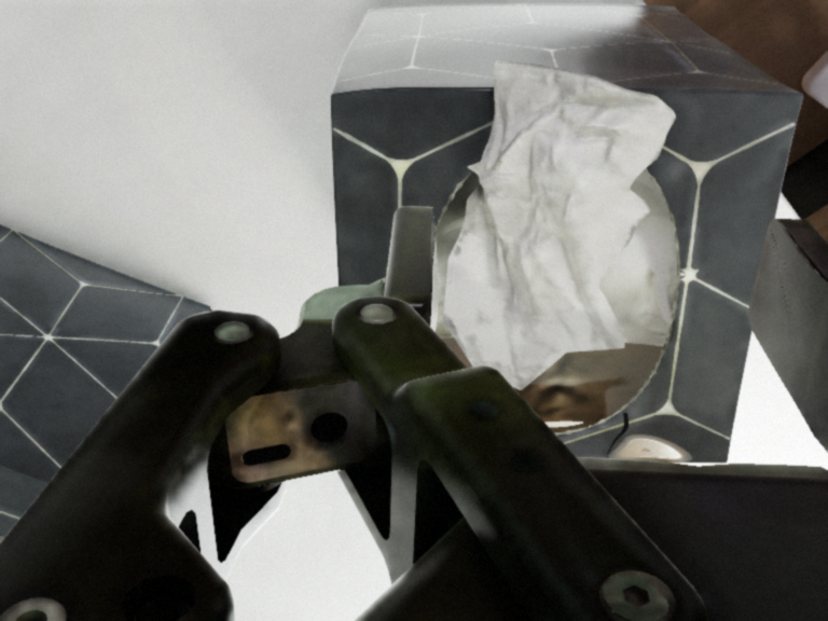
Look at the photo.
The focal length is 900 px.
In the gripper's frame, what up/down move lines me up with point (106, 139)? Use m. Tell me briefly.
Move the gripper 0.046 m down.
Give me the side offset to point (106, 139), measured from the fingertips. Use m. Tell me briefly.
Maybe 0.161 m left.
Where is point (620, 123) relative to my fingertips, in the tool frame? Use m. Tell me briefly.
Move 0.010 m right, 0.013 m up and 0.033 m forward.
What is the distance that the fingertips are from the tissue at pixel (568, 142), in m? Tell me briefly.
0.040 m in a straight line.
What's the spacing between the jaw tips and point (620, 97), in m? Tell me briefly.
Looks like 0.038 m.
